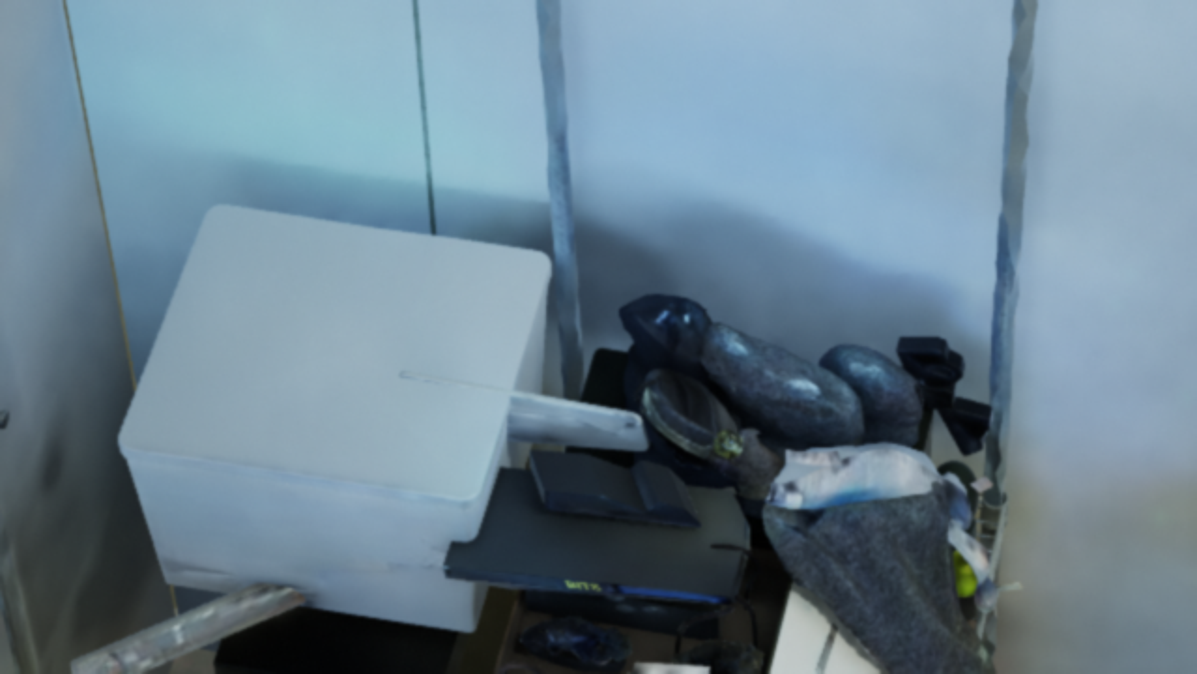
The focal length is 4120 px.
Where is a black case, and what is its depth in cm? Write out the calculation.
Location: (621, 545)
Edges: (598, 623), (624, 468)
Span in the image = √((624 − 598)² + (623 − 468)²) = 157 px
Actual span ≈ 17.4 cm
Depth = focal length × actual span / span in the image = 4120 × 17.4 / 157 = 456.6 cm
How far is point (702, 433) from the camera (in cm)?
445.4
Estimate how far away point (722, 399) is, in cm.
454.3
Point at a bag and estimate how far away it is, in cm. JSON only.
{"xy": [833, 467], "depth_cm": 445.5}
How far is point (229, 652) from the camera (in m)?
4.64
